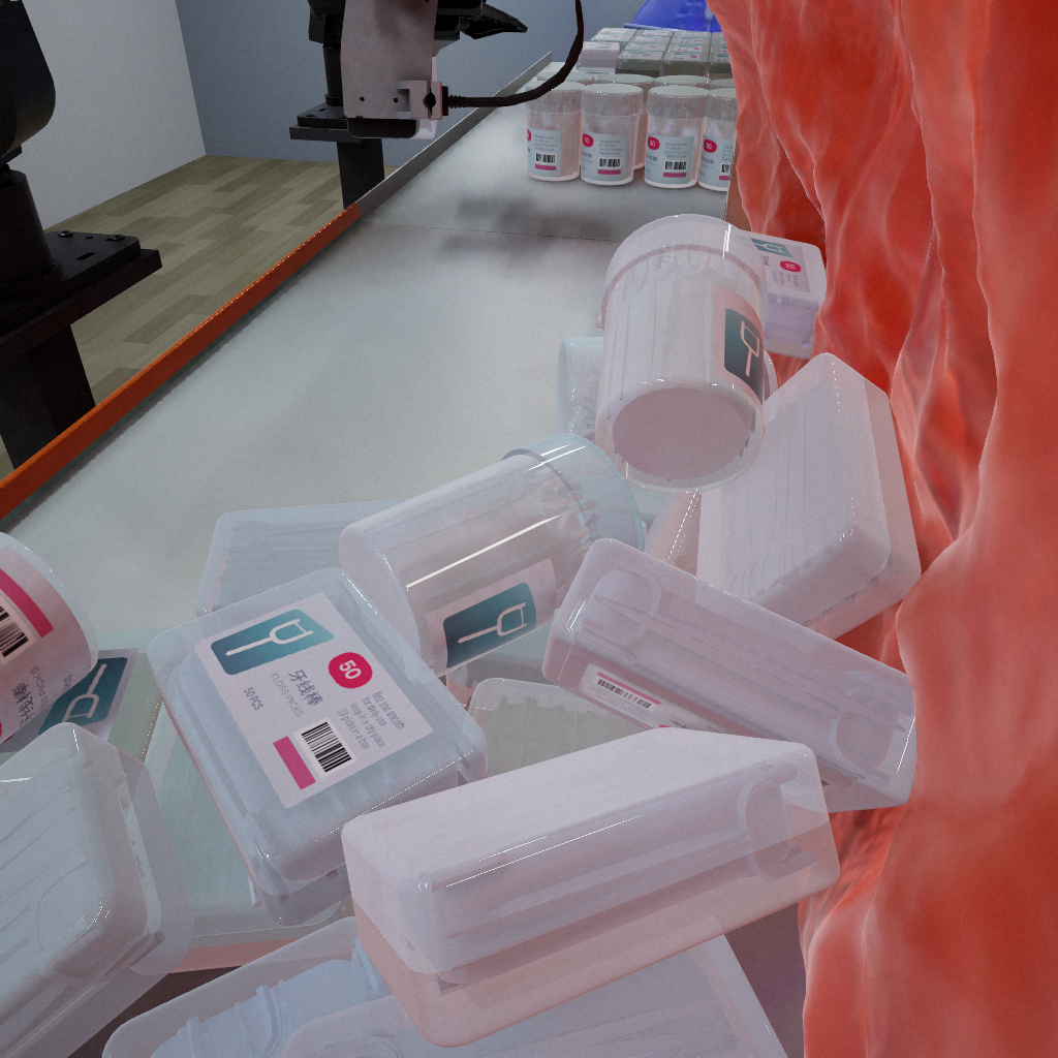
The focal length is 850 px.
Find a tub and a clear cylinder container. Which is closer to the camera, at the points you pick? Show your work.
Tub: pixel (617, 95), depth ~ 71.8 cm
Clear cylinder container: pixel (487, 591), depth ~ 22.2 cm
Depths: 22.2 < 71.8
Closer to the camera: clear cylinder container
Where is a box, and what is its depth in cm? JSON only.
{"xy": [514, 946], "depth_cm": 12.9}
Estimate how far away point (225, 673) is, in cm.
20.9
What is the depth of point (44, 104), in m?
0.47
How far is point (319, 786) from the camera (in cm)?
18.3
